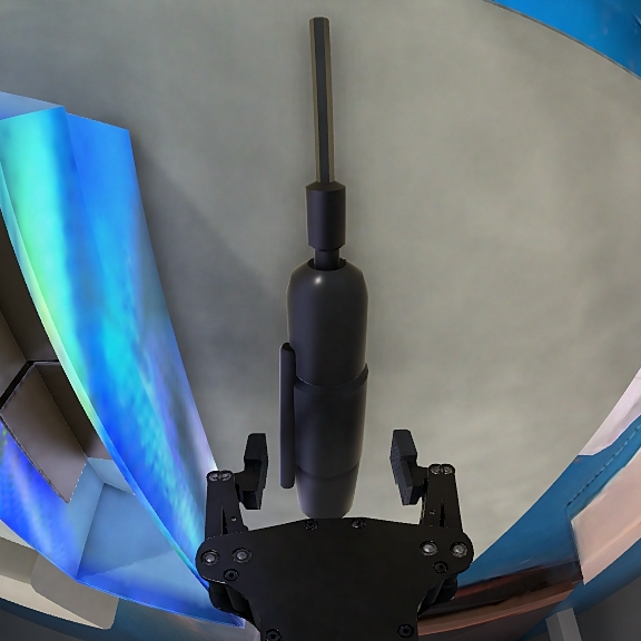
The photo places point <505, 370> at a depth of 18.4 cm.
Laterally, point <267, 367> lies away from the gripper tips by 3.0 cm to the left.
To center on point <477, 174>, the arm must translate right.
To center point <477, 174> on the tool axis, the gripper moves 5.3 cm to the right and 12.3 cm up.
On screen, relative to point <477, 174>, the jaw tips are lower.
